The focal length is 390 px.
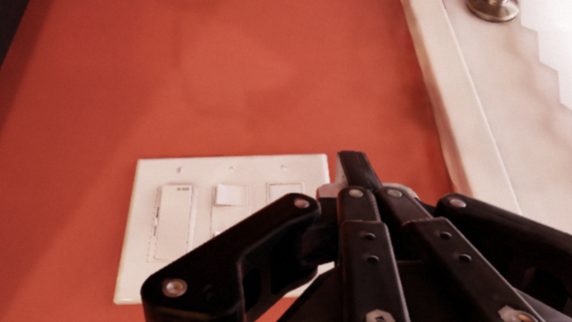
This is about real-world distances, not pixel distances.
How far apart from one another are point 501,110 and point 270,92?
23.6 centimetres

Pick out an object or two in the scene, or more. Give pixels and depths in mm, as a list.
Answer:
- light switch (175, 224): 313 mm

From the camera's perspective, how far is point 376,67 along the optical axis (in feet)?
1.372

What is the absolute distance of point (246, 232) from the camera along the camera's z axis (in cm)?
10.5

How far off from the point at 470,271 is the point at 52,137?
0.384 metres

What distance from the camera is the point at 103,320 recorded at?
28.5 cm

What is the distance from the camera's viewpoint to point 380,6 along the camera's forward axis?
1.538 ft

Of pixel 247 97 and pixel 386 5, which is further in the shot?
pixel 386 5

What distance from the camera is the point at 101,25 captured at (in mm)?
440

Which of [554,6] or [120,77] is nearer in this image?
[120,77]

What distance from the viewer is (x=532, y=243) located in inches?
4.08

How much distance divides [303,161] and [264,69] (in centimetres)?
12.4

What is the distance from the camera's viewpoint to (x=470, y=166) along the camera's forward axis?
0.339 metres

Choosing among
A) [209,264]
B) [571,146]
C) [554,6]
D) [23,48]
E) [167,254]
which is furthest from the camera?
[554,6]

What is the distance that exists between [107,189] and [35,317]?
10.7 centimetres

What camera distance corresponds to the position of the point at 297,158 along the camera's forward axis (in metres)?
0.349

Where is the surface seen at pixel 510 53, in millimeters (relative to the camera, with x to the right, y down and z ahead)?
(252, -120, 436)

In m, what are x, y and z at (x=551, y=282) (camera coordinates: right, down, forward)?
(0.077, 0.035, 0.113)
